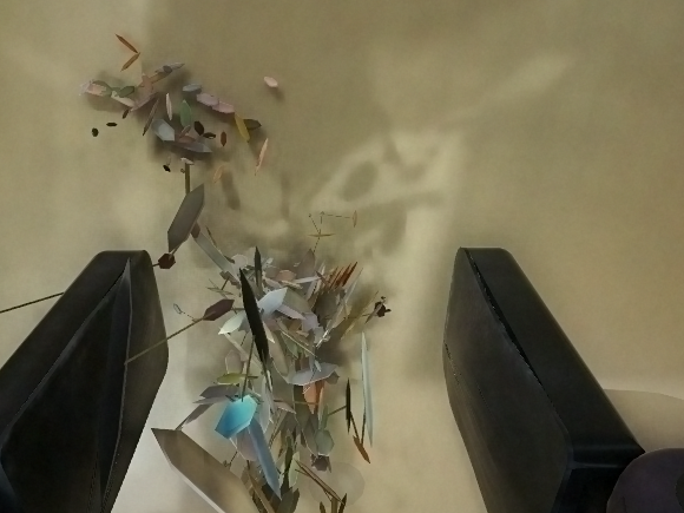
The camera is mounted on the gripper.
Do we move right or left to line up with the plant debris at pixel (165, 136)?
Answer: left
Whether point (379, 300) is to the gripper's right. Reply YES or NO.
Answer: YES
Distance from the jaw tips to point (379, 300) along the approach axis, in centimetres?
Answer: 1.3 centimetres
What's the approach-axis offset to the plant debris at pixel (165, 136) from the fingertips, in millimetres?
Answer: 15 millimetres
